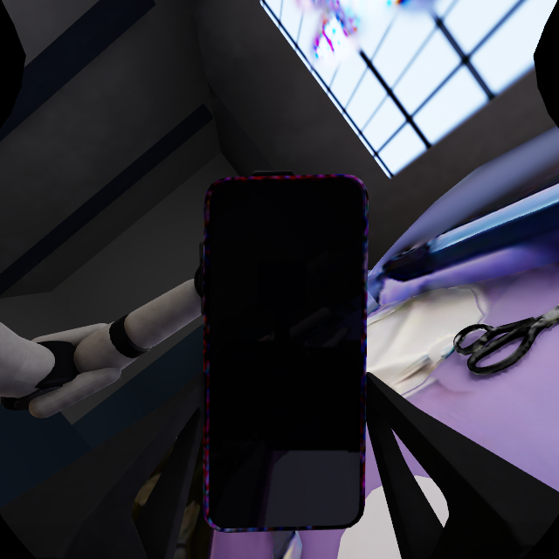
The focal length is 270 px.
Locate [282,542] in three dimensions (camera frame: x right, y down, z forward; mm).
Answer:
(3, 294, 303)

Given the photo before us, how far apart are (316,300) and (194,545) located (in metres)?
1.027

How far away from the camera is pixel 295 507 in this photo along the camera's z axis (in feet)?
0.397

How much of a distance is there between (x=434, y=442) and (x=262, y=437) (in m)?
0.073

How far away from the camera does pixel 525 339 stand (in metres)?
0.320

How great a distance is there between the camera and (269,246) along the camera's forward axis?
119 mm

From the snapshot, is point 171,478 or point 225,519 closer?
point 171,478

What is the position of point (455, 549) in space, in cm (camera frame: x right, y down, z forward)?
(4.1, 6.4, 6.4)

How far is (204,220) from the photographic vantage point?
119 mm

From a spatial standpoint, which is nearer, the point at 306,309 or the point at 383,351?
the point at 306,309

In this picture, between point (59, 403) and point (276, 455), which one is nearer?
point (276, 455)

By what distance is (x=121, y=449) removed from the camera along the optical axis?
2.77 inches

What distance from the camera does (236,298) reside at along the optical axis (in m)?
0.119

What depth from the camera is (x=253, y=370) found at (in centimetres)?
12.0

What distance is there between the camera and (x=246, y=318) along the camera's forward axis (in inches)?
4.70

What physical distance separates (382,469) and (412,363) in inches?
14.23

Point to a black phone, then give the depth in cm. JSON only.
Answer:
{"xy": [255, 318], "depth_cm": 11.9}

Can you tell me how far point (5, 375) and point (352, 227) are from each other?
402mm
